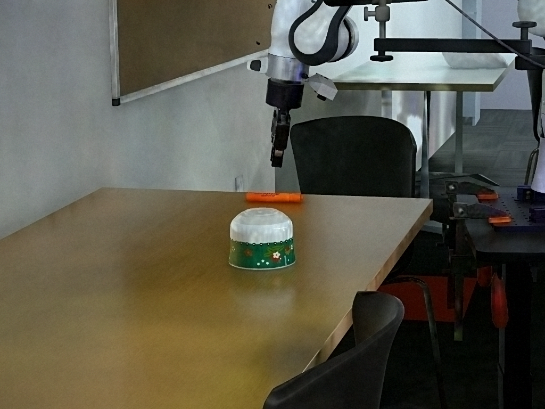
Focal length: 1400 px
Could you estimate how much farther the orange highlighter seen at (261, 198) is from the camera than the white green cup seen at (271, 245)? Approx. 1.9 feet.
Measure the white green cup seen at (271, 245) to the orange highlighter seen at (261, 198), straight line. Approx. 1.9 feet.
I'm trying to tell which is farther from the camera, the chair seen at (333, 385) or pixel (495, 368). Pixel (495, 368).
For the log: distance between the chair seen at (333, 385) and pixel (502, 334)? Approx. 3.5 feet.
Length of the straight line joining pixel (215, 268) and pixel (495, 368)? Approx. 6.4 feet.
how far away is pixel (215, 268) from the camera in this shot Approx. 8.0 feet.
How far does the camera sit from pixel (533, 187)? Approx. 8.4 feet.
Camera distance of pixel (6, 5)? Approx. 8.8 feet.
